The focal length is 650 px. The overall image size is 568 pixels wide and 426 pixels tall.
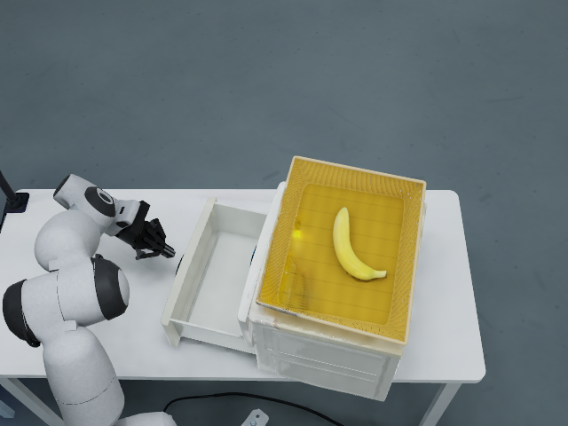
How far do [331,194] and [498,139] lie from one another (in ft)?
5.78

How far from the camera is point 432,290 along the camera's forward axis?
1.83 m

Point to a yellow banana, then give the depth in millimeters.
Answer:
(340, 248), 1469 millimeters

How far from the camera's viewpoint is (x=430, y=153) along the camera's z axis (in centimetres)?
304.2

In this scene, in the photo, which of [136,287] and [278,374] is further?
[136,287]

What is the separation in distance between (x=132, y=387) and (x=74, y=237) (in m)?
1.44

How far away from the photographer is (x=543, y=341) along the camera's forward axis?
2.52m

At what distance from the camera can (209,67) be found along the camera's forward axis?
338.0 cm

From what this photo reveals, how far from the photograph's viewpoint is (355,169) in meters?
1.56

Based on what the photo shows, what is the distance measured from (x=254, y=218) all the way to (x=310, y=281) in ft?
1.35

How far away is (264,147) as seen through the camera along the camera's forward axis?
10.105 feet

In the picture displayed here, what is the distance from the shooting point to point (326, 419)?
236.8 centimetres

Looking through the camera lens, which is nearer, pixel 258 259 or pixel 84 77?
pixel 258 259

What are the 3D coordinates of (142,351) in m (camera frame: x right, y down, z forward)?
(-0.381, 0.374, 1.746)

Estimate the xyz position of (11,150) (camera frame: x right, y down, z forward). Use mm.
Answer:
(-1307, -300, 3104)

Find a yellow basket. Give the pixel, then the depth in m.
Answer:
(382, 232), 1.533 m

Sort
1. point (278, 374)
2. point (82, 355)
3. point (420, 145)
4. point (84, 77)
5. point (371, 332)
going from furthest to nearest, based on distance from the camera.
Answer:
point (84, 77) > point (420, 145) > point (278, 374) > point (371, 332) > point (82, 355)

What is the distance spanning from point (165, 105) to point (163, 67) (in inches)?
10.41

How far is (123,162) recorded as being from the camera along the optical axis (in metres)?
3.05
